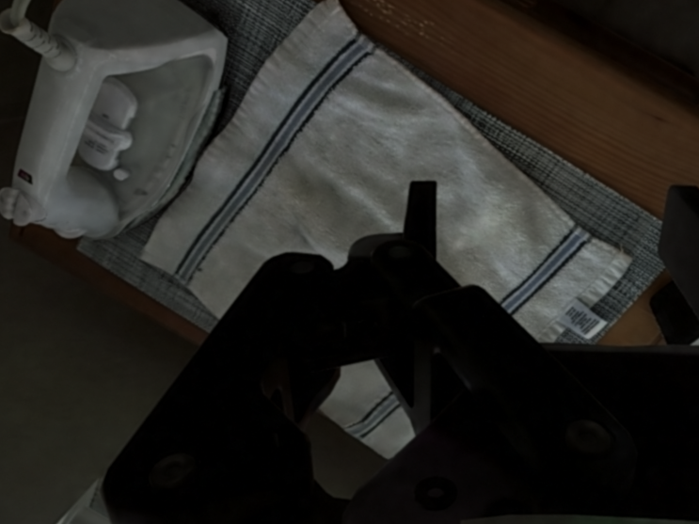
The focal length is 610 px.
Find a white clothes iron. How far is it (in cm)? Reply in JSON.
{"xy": [134, 154], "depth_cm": 47.7}
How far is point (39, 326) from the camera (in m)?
0.631
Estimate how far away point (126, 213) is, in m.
0.517
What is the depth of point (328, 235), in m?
0.501
